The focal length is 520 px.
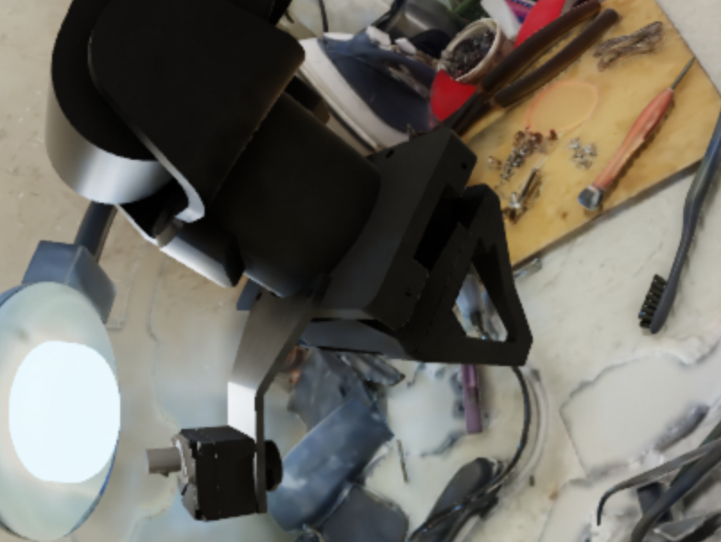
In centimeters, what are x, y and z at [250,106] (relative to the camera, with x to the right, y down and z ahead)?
(-3.0, -4.4, 13.5)

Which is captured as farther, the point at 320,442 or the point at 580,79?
the point at 320,442

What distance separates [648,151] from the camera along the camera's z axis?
10.58 inches

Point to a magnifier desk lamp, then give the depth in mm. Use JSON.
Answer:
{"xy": [15, 356], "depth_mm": 222}

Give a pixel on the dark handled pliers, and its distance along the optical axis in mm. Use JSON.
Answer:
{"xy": [461, 124], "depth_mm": 417}

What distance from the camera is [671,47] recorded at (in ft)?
0.915

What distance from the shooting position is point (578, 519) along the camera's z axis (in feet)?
0.753

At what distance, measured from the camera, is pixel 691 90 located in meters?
0.256

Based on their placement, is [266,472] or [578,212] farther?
[578,212]

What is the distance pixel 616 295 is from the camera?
10.36 inches

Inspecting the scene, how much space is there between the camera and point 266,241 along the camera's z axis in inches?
6.13

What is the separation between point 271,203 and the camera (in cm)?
15.0

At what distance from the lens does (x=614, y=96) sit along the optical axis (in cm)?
30.7

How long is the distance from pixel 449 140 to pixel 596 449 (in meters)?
0.181

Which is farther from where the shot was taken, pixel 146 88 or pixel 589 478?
pixel 589 478

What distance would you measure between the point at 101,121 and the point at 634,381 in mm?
251

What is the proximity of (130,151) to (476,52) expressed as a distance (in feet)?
2.009

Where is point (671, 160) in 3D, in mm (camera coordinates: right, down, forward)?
(169, -68, 253)

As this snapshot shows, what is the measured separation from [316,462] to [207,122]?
311mm
